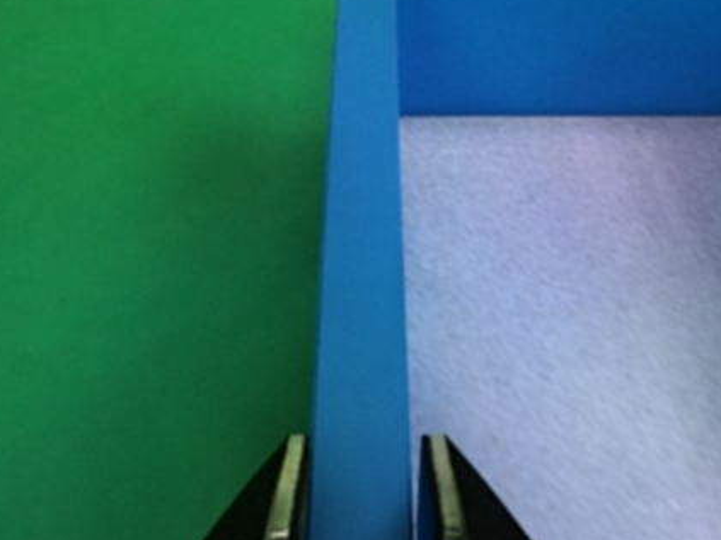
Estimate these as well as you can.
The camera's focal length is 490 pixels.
Say the depth of the point at (595, 188). (Unit: cm) Just the number.
Answer:
23.5
What's the camera's distance to the point at (125, 67) in cm? Just the number.
Answer:
32.0
The point at (307, 203) vs the point at (391, 125): is the first one farther from the camera? (yes/no)
Answer:
Yes.
Which of the point at (551, 92) and the point at (336, 380) is at the greater distance from the camera?
Answer:
point at (551, 92)
What's the distance from my viewpoint to the point at (394, 234) in cm? Just the number.
Answer:
12.0
The point at (125, 67) is how far from the point at (551, 92) in cm? Just the number.
Answer:
27.0
